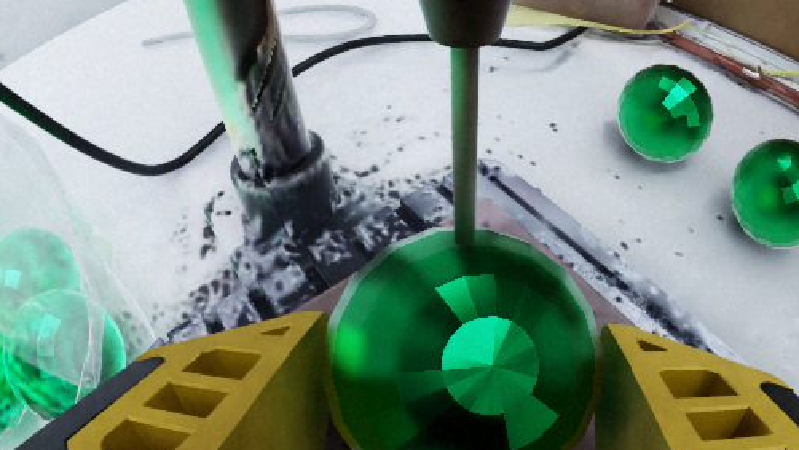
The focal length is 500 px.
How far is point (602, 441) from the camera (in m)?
0.086
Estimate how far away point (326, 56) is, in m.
0.291
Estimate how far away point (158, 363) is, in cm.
6.6
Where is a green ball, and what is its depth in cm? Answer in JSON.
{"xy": [429, 359], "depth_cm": 6.5}
